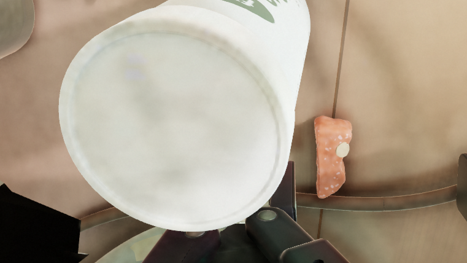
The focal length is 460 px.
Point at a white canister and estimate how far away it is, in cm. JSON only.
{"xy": [208, 91], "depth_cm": 7.7}
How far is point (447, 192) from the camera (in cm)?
17.9
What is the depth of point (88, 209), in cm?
20.7
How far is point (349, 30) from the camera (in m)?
0.161
